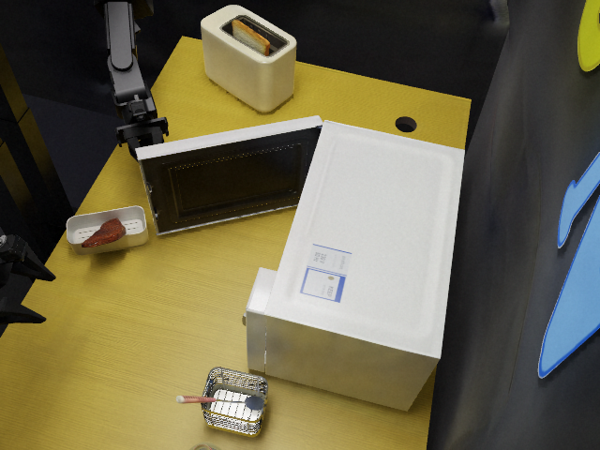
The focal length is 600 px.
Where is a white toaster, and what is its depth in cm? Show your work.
Location: (230, 66)
Opposite edges: (200, 28), (294, 84)
Size in pixels = √((294 - 200)² + (84 - 28)²) = 109 px
Physical size ≈ 25.9 cm
Depth = focal length · physical size / size in pixels = 600 · 25.9 / 109 = 142.6 cm
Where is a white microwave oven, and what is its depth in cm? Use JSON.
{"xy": [385, 278], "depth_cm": 94.4}
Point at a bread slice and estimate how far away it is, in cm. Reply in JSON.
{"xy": [261, 42], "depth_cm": 136.4}
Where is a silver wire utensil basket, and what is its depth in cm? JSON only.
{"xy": [246, 421], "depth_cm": 96.1}
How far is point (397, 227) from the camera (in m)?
1.00
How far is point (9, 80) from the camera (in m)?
1.10
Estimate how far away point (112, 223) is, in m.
1.24
